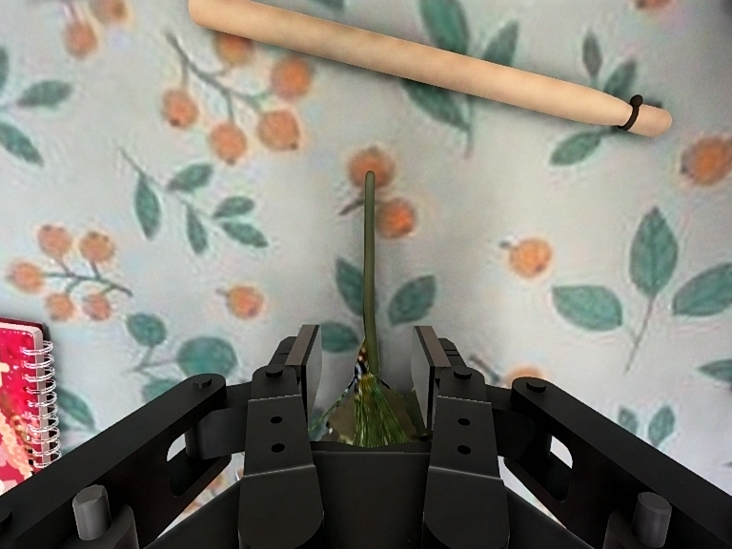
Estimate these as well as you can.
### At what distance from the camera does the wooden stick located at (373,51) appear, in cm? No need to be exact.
19

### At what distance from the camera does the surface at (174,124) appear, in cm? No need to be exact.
21

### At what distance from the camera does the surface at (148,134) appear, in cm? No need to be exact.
21

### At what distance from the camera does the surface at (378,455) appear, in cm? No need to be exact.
8

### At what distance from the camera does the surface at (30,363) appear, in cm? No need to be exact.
23

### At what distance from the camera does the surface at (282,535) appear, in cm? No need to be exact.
5

